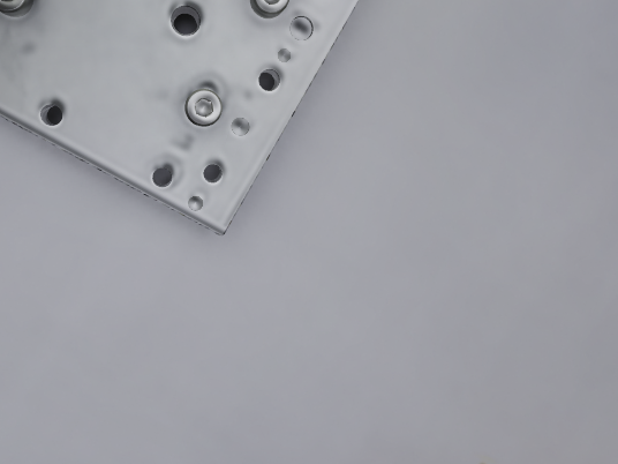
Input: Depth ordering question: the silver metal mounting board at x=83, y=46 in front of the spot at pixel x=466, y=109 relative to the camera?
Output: Yep.
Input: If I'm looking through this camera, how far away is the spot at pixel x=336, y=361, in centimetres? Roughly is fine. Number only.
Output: 26
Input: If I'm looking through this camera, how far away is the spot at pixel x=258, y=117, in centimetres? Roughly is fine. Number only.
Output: 19
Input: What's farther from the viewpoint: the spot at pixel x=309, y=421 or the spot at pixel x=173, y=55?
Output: spot at pixel x=309, y=421
